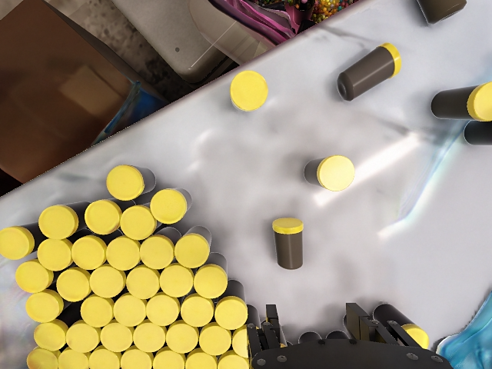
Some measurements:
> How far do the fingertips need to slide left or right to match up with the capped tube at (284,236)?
10 millimeters to the left.
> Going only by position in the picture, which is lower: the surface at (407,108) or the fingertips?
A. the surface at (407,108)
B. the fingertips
B
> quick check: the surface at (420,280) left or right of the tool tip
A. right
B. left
A
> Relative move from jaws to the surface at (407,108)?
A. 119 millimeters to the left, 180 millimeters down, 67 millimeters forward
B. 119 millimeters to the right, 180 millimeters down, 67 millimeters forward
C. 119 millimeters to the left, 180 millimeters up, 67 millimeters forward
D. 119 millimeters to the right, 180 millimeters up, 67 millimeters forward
D
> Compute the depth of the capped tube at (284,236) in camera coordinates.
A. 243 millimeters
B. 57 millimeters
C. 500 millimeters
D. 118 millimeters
A
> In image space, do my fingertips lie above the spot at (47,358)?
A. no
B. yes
B
